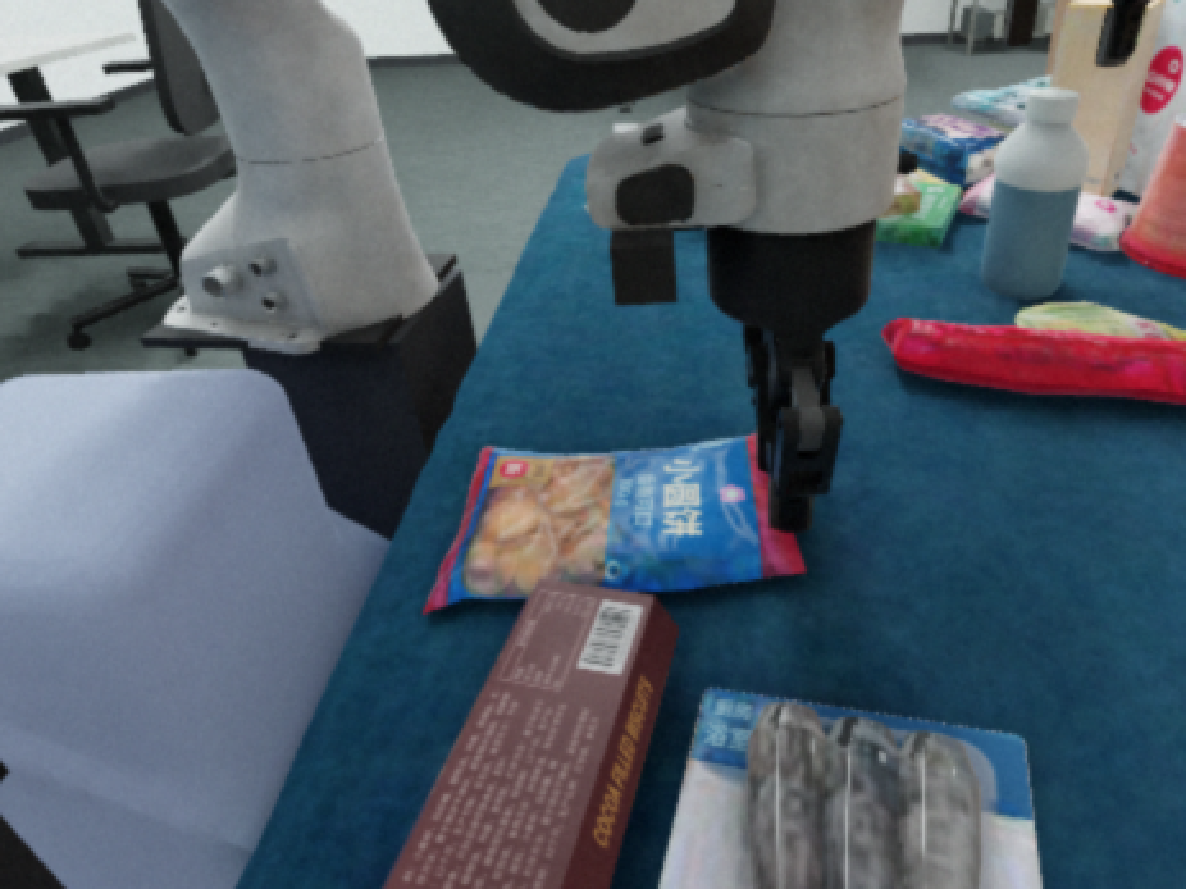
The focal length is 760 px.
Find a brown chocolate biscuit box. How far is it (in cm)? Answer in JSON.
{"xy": [567, 675], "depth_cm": 29.7}
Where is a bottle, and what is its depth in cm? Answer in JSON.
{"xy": [1048, 198], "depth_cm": 57.7}
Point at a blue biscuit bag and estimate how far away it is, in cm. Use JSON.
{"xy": [657, 523], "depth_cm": 39.6}
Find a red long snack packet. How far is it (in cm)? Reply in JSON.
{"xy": [1182, 370], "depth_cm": 47.1}
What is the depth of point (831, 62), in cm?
26.7
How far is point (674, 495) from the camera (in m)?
0.41
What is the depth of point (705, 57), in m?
0.25
